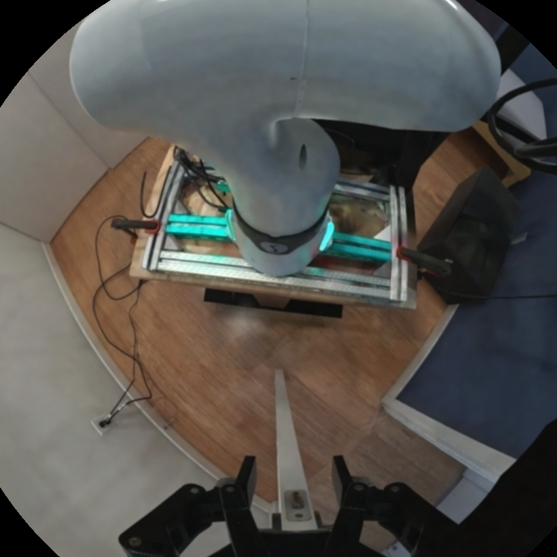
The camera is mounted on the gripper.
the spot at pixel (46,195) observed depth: 38 inches
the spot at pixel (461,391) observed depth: 25 inches
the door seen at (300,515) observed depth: 6 inches
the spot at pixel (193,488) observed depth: 3 inches
